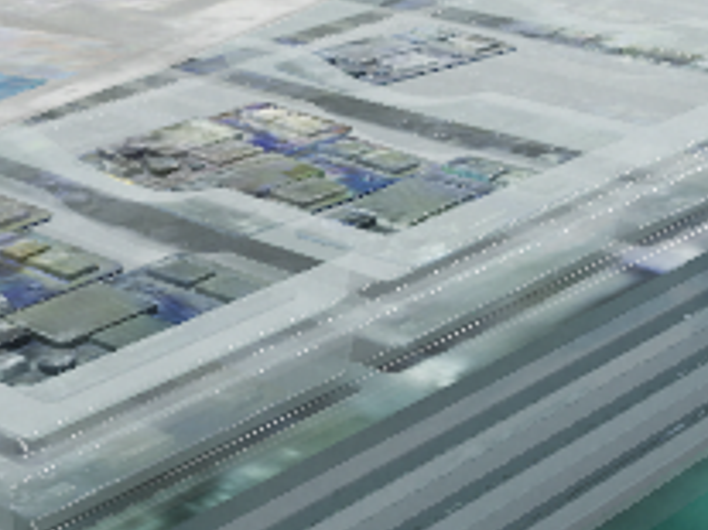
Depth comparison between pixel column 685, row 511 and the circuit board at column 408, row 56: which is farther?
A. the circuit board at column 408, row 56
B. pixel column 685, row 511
A
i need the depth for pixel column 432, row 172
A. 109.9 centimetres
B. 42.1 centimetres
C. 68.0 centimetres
B
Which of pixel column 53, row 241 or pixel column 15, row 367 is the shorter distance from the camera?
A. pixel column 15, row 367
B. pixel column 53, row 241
A
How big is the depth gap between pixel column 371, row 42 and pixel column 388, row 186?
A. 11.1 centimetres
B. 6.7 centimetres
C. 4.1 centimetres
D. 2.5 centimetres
A
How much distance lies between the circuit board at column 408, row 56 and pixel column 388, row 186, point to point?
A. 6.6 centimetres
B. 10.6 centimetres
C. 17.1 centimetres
B
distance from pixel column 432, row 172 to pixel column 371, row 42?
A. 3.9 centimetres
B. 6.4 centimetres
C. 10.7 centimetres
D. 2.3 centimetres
C
